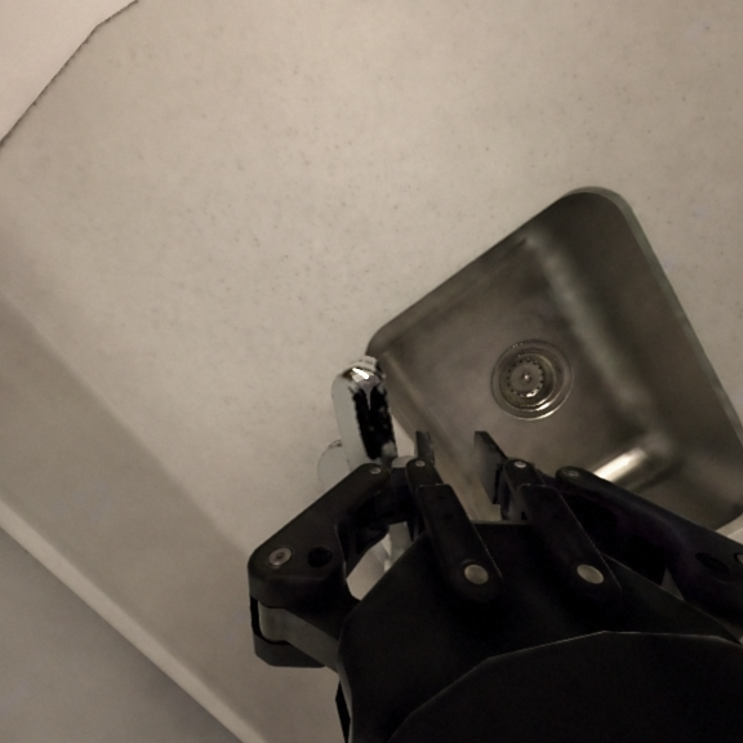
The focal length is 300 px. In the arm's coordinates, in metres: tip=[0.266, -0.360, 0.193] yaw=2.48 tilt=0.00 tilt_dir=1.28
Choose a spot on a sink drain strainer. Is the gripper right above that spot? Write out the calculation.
Sink drain strainer: pixel (535, 382)
Spot straight below the gripper: (418, 364)
Gap right in the image: about 0.182 m
Gap up in the image: about -0.027 m
Image right, in the arm's axes = (cos(yaw), sin(yaw)) = (cos(2.48), sin(2.48)) = (-0.789, 0.614)
Image up, in the arm's axes = (-sin(yaw), cos(yaw)) = (-0.614, -0.789)
Move = gap right * image right + gap up * image up = 0.182 * (-0.789, 0.614) + (-0.027) * (-0.614, -0.789) = (-0.127, 0.133) m
New position = tip + move = (0.266, -0.360) + (-0.127, 0.133) = (0.139, -0.227) m
Distance to move = sqrt((-0.127)^2 + 0.133^2) = 0.184 m
Lined up (within 0.02 m)? 0.184 >= 0.02, so no
